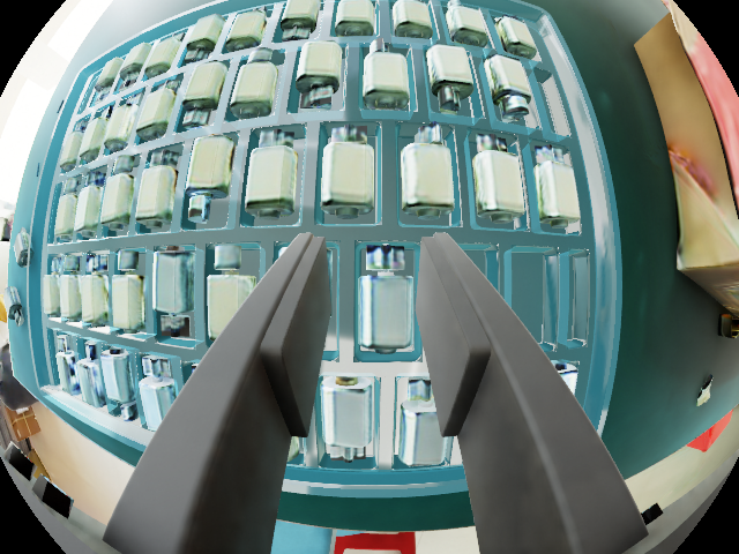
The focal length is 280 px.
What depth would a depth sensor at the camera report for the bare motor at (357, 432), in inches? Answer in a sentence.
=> Looking through the camera, the bare motor at (357, 432) is about 3.7 inches away.
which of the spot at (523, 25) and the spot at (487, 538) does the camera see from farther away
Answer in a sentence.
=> Of the spot at (523, 25) and the spot at (487, 538), the more remote from the camera is the spot at (523, 25).
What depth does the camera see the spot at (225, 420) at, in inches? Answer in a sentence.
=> Judging by eye, the spot at (225, 420) is 0.9 inches from the camera.
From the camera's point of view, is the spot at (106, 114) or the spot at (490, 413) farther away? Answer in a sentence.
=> Out of the spot at (490, 413) and the spot at (106, 114), the one further from the camera is the spot at (106, 114).
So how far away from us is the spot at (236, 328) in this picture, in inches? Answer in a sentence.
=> Looking through the camera, the spot at (236, 328) is about 1.4 inches away.
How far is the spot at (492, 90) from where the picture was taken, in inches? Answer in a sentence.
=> Measured from the camera, the spot at (492, 90) is 4.2 inches away.
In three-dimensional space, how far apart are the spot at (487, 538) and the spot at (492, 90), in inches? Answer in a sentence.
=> The estimated distance from the spot at (492, 90) to the spot at (487, 538) is 6.1 inches.
